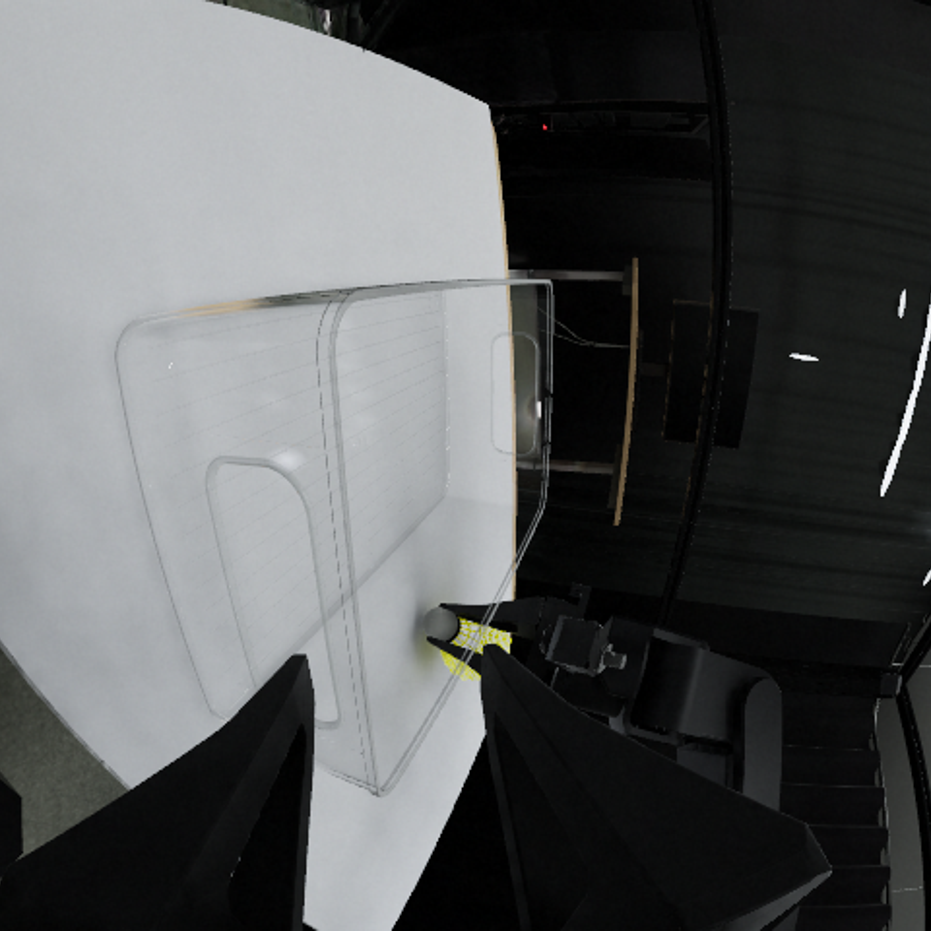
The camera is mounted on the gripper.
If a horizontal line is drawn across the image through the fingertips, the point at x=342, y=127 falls above it.
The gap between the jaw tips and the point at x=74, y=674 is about 9.7 cm.
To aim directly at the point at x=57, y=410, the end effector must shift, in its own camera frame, up.
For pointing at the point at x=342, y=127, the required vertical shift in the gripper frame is up.
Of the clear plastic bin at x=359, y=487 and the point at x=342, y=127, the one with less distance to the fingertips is the clear plastic bin at x=359, y=487.
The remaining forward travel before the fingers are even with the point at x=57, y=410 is 3.3 cm.
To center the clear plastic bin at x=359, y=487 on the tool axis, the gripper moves 1.2 cm left and 2.5 cm down.
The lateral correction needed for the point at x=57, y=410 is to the left.
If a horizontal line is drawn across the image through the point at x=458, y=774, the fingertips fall above it.
